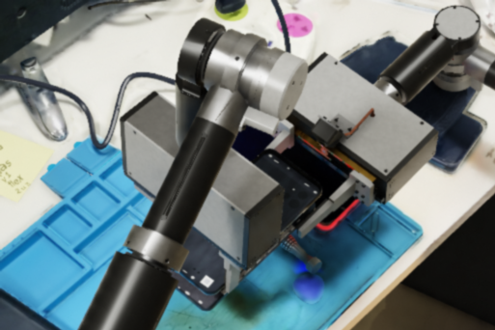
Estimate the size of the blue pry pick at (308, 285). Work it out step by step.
Physical size ≈ 3.4 cm
Opposite edges: (299, 276), (321, 299)
Size in the image = √((321 − 299)² + (299 − 276)²) = 32 px
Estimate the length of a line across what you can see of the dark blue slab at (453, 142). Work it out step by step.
Physical size ≈ 3.5 cm
Opposite edges: (442, 134), (468, 152)
Size in the image = √((468 − 442)² + (152 − 134)²) = 32 px
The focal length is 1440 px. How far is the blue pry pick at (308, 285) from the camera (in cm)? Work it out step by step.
Distance from the camera = focal length × physical size / size in the image = 1440 × 3.4 / 32 = 153.0 cm
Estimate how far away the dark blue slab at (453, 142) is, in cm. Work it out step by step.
Distance from the camera = focal length × physical size / size in the image = 1440 × 3.5 / 32 = 157.5 cm
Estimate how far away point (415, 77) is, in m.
1.500
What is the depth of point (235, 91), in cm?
109.2
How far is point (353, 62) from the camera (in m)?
1.639
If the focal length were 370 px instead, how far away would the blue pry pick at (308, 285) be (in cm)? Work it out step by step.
Distance from the camera = focal length × physical size / size in the image = 370 × 3.4 / 32 = 39.3 cm
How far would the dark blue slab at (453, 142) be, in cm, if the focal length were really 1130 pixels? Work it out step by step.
Distance from the camera = focal length × physical size / size in the image = 1130 × 3.5 / 32 = 123.6 cm
